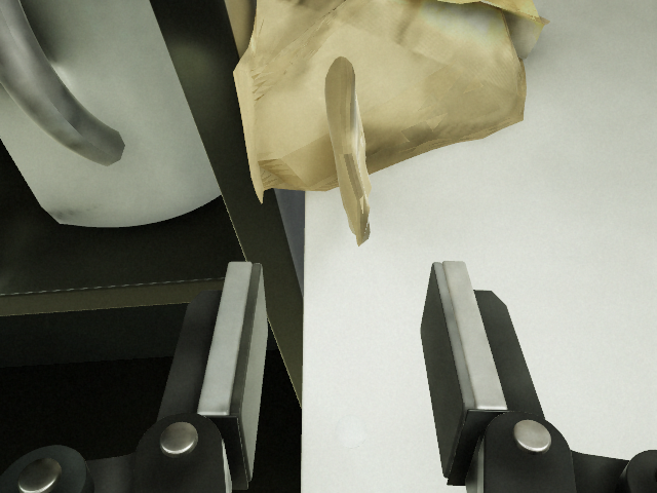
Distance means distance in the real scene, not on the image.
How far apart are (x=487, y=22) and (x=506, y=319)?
0.210 meters

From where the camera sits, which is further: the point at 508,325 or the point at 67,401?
the point at 67,401

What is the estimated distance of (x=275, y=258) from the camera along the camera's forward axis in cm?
34.2

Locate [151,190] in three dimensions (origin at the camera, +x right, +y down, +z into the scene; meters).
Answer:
(-0.115, -0.036, 0.369)

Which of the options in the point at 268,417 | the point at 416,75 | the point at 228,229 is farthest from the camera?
the point at 268,417

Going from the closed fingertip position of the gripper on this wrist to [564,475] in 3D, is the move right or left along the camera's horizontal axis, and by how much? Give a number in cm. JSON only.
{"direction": "right", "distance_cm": 2.8}

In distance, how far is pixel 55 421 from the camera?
1.041 m

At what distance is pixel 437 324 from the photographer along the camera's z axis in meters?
0.109

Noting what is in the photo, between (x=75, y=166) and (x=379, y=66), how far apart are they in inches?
7.87

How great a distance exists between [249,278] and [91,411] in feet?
3.496

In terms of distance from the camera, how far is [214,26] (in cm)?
22.2

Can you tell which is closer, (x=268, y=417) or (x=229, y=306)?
(x=229, y=306)

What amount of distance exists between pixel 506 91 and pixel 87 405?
3.326 ft

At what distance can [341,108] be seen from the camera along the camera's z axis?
0.548 feet

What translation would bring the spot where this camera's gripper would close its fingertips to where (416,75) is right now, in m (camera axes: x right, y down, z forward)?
(0.036, -0.088, 0.135)

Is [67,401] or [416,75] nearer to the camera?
[416,75]

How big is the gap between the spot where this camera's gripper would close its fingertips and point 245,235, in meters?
0.208

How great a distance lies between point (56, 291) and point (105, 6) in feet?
0.630

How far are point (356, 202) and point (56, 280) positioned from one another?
0.929 feet

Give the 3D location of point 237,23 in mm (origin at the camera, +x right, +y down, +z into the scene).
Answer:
(-38, -93, 237)

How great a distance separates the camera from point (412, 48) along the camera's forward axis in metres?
0.262

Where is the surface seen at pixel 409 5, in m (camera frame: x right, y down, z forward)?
(0.038, -0.113, 0.268)

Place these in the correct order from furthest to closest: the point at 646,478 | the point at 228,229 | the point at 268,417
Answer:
the point at 268,417
the point at 228,229
the point at 646,478

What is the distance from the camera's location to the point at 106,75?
0.301m

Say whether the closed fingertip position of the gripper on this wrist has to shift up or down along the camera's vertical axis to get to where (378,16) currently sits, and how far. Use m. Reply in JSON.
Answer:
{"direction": "up", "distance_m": 0.116}

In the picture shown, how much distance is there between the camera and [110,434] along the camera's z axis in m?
1.014

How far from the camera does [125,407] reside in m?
1.044
